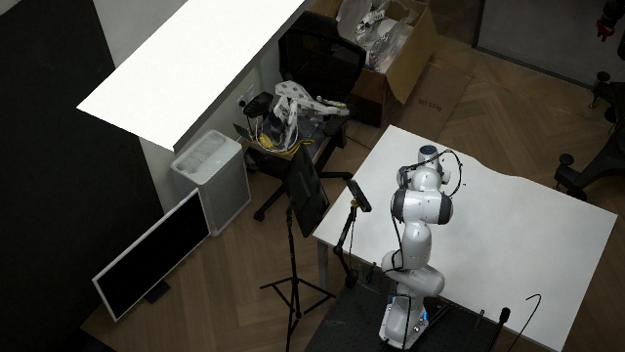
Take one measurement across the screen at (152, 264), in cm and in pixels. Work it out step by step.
True size ≈ 71.1 cm
Endpoints: (105, 306), (205, 218)
Size in the image = √((205 − 105)² + (306 − 218)²) = 133 px
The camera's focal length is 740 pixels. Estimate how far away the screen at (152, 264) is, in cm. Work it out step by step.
Distance = focal length × true size / size in the image = 740 × 71.1 / 133 = 395.6 cm
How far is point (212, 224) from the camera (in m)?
4.27
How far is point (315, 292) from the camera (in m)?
4.12
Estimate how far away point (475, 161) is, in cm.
371.6
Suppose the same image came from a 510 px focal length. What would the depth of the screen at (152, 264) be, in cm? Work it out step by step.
Distance = focal length × true size / size in the image = 510 × 71.1 / 133 = 272.6 cm
